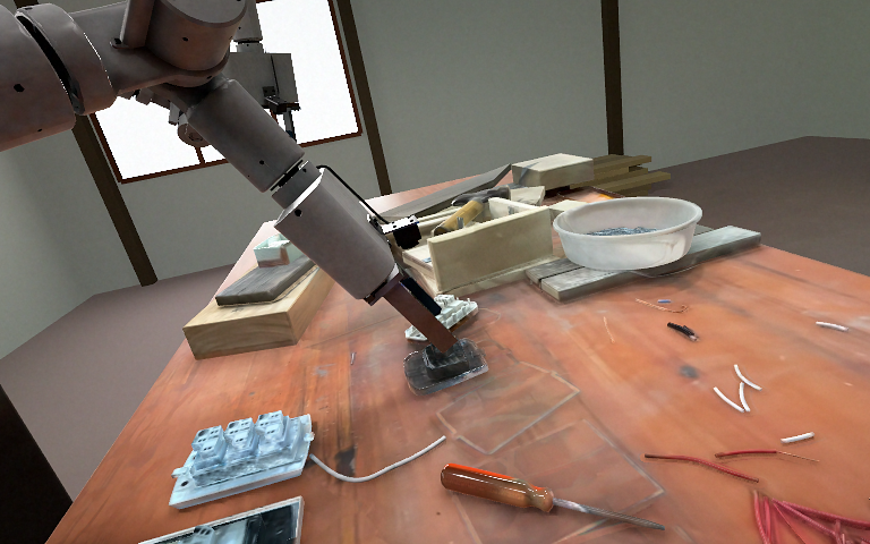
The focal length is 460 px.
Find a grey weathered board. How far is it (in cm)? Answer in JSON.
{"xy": [259, 291], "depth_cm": 62.1}
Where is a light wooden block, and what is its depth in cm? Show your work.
Pixel: (207, 338)
Endpoints: (189, 344), (325, 298)
Size in the image = √((325 - 189)² + (344 - 298)²) = 144 px
Actual size ≈ 19.7 cm
Depth = focal length · actual size / size in the image = 460 · 19.7 / 144 = 62.9 cm
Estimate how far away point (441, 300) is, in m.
0.578
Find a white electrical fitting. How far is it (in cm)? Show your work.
Pixel: (239, 457)
Endpoints: (171, 475), (313, 436)
Size in the image = √((313 - 171)² + (475 - 436)²) = 147 px
Actual size ≈ 12.2 cm
Depth = focal length · actual size / size in the image = 460 · 12.2 / 147 = 38.2 cm
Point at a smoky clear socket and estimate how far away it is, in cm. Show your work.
Pixel: (438, 368)
Endpoints: (405, 377), (484, 349)
Size in the image = √((484 - 405)² + (377 - 349)²) = 84 px
Actual size ≈ 8.9 cm
Depth = focal length · actual size / size in the image = 460 · 8.9 / 84 = 48.7 cm
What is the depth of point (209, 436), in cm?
39.3
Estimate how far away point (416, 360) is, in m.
0.500
